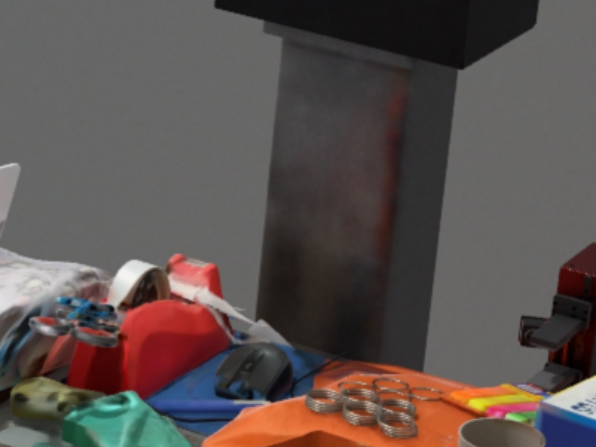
Along the viewing direction, how far away is the point at [311, 377], in metres? Digits only.
3.47
Measure how far the point at [415, 305] and the point at [514, 400] are from each other. Use metres. Digits only.
0.43
I'm wondering how far the point at [589, 333] is from the black computer mouse at [250, 372]. Use metres. Digits only.
0.34
Need depth of the black computer mouse at [250, 372] from the camera. Use metres. Digits only.
3.40
Does the point at [514, 400] fall at a range of less than 2 m from the camera? (Y/N)
N
